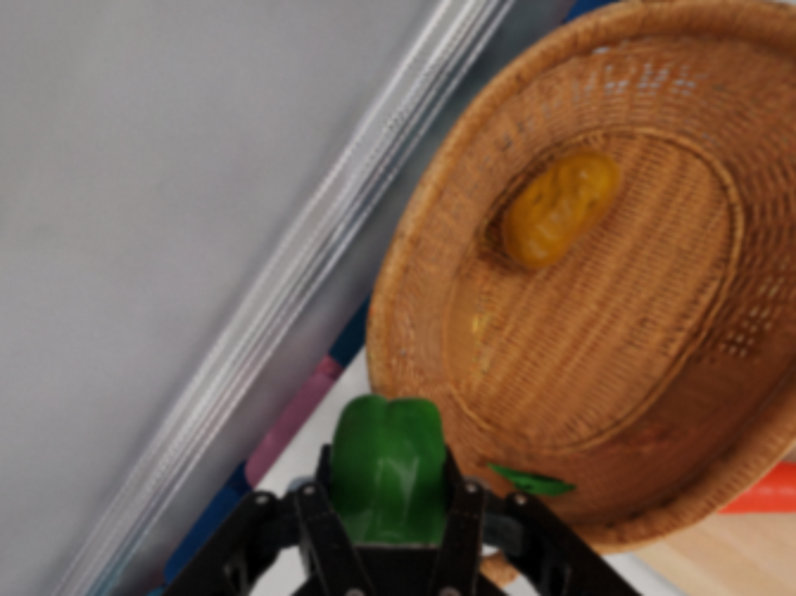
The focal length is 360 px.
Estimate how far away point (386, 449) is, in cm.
16.5
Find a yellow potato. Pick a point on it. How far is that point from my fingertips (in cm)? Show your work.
Where the fingertips would meet: pixel (386, 460), depth: about 20.0 cm
Yellow potato: pixel (559, 195), depth: about 25.4 cm
Ahead = object depth - fingertip depth = 25.4 - 20.0 = 5.4 cm
Right of the fingertips: about 12.5 cm
Down from the fingertips: about -16.7 cm
Total distance = sqrt(ahead^2 + right^2 + down^2) = sqrt(5.4^2 + 12.5^2 + (-16.7)^2) = 21.5 cm
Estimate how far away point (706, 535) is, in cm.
26.3
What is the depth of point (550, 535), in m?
0.124
